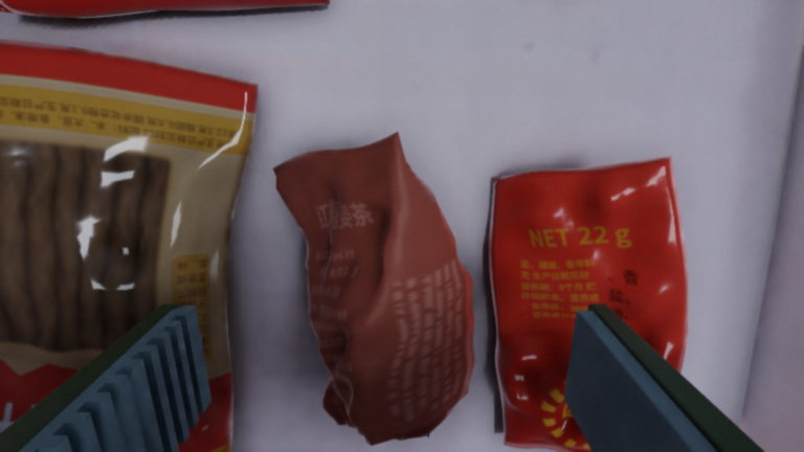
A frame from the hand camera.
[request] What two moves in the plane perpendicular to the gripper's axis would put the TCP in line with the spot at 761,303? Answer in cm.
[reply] 14.7 cm right, 2.5 cm down
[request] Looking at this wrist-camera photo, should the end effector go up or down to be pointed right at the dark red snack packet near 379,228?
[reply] up
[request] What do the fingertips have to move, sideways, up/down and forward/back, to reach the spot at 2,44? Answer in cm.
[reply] 9.3 cm left, 6.6 cm up, 3.2 cm forward
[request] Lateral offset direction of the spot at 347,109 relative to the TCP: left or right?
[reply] left
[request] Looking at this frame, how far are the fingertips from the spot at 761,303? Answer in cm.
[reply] 16.5 cm
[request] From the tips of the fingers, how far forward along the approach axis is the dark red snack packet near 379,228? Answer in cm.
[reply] 1.6 cm
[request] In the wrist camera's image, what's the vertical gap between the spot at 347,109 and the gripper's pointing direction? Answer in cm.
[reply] 5.0 cm up
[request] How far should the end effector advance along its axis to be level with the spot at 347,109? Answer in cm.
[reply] 5.1 cm
